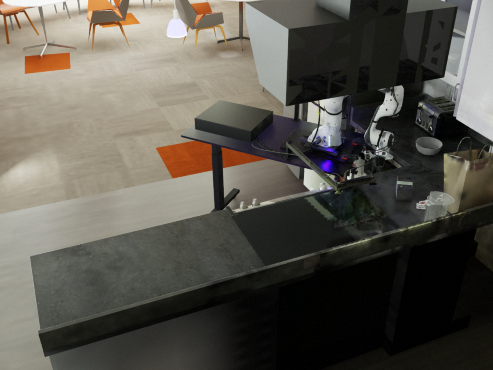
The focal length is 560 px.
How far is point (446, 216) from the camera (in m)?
2.927
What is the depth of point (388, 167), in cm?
402.8
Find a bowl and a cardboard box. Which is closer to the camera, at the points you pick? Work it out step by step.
Bowl: at (424, 140), depth ≈ 375.3 cm
Cardboard box: at (402, 185), depth ≈ 319.7 cm
Compare the depths: 319.7 < 375.3
Answer: cardboard box
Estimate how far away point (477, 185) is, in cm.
304.2
